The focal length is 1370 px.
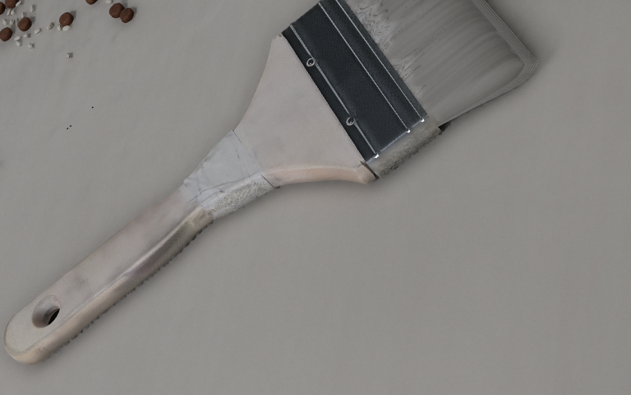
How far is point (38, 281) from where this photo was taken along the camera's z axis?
0.58 m

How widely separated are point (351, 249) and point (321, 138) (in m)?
0.05

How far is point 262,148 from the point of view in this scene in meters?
0.53

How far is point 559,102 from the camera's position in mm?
482

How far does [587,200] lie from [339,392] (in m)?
0.11

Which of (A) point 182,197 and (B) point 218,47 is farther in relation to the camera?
(B) point 218,47

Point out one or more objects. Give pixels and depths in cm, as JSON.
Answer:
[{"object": "paint brush", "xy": [374, 59], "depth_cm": 52.4}]

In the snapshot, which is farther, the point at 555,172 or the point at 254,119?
the point at 254,119

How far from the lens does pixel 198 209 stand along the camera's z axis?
53.3cm

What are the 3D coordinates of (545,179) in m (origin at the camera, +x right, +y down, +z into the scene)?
(0.079, -0.006, 0.467)

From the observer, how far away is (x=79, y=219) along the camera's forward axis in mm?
584

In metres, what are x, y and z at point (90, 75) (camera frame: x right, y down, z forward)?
(-0.104, -0.057, 0.633)

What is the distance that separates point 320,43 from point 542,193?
0.12 meters

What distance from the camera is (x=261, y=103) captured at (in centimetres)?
54.5

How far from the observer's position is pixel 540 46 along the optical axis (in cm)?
50.0

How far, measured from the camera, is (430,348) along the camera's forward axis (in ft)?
1.50

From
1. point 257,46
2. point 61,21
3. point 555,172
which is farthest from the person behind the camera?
point 61,21

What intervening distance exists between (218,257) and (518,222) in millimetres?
125
